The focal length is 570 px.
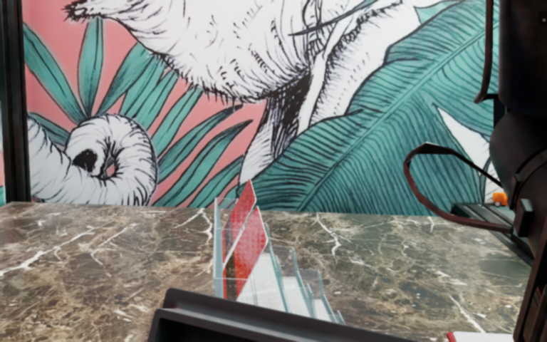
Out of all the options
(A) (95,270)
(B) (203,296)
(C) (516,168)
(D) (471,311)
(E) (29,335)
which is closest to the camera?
(B) (203,296)

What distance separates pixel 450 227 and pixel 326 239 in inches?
7.71

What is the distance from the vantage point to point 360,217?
2.767 ft

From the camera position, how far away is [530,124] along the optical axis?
0.291 meters

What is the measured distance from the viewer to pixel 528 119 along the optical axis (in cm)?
29.6

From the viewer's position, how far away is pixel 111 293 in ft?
1.761

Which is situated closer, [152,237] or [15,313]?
[15,313]

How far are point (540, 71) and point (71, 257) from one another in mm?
531

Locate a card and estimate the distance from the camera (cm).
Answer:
[239, 256], 37.2 cm

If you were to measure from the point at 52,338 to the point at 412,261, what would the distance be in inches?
15.56

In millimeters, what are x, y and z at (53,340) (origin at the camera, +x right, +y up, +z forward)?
(-171, -132, 442)

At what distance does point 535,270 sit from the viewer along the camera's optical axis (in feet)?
0.771

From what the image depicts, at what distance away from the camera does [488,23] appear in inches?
10.38

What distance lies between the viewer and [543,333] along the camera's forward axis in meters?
0.218

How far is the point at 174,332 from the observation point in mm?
215

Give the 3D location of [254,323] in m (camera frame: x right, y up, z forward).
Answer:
(-0.007, -0.056, 0.208)

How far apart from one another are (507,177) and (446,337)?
0.742 ft

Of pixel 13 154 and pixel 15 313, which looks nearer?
pixel 15 313
